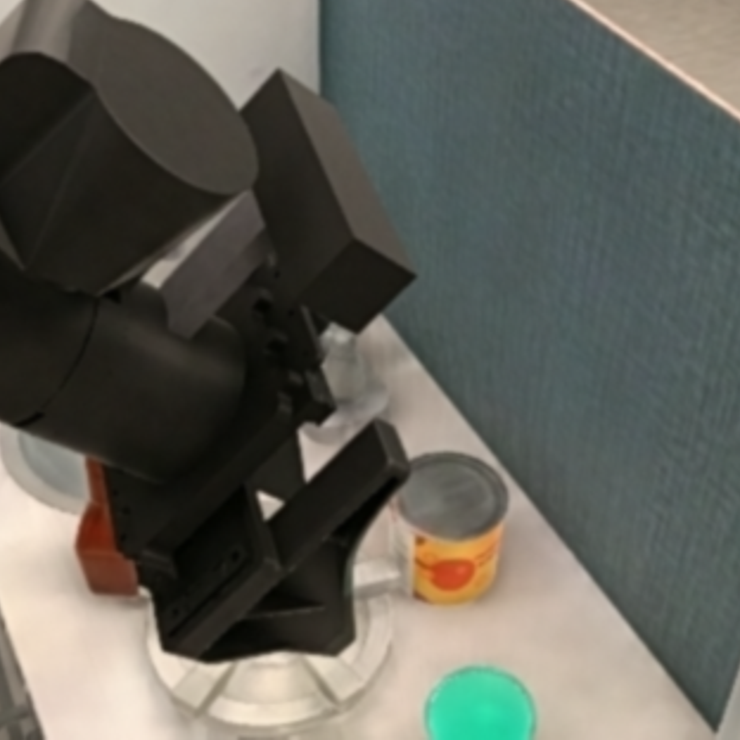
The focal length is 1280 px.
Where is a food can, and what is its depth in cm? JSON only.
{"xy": [435, 556], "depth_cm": 66.1}
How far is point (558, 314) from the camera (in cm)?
65.7
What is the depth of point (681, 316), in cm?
55.9
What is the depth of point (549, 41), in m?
0.591
